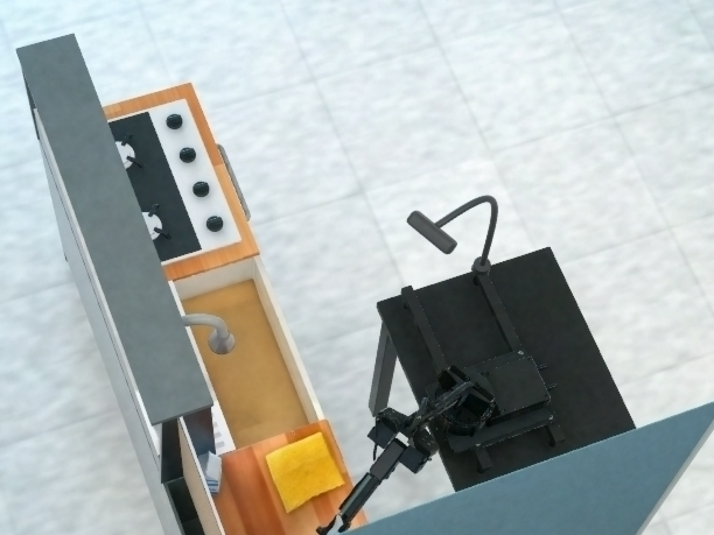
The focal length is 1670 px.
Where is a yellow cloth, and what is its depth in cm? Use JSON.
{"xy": [302, 481], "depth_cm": 285.0}
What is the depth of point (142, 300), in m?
2.666
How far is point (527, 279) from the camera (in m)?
3.094
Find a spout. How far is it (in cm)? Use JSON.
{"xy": [217, 340], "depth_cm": 278.8}
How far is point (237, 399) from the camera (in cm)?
302.5
